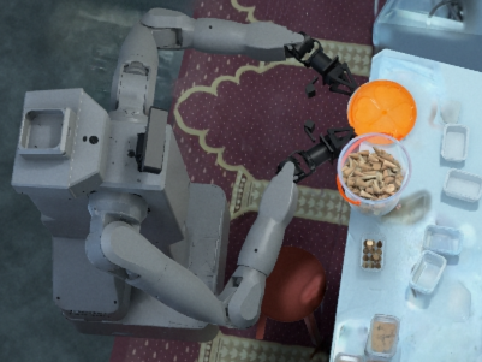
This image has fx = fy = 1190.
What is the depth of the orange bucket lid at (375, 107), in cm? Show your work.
Real span ≈ 20.5 cm
Edges: (348, 104), (416, 113)
Span in the image = √((416 − 348)² + (113 − 104)²) = 69 px
Depth = focal length × real span / span in the image = 1190 × 20.5 / 69 = 353.6 cm
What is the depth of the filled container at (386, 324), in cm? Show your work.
Real span ≈ 11.6 cm
Edges: (380, 355), (386, 315)
Span in the image = √((386 − 380)² + (355 − 315)²) = 40 px
Depth = focal length × real span / span in the image = 1190 × 11.6 / 40 = 345.1 cm
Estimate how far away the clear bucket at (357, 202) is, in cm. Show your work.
Real span ≈ 21.8 cm
Edges: (346, 200), (401, 144)
Span in the image = √((401 − 346)² + (200 − 144)²) = 78 px
Depth = focal length × real span / span in the image = 1190 × 21.8 / 78 = 332.6 cm
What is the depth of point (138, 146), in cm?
300.7
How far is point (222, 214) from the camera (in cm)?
393.5
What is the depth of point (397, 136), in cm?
348.9
